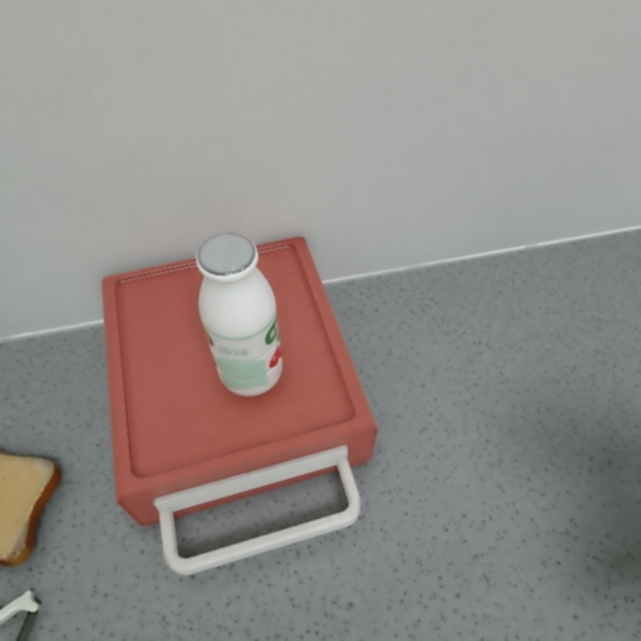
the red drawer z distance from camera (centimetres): 39.8
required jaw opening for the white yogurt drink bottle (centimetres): 4.9
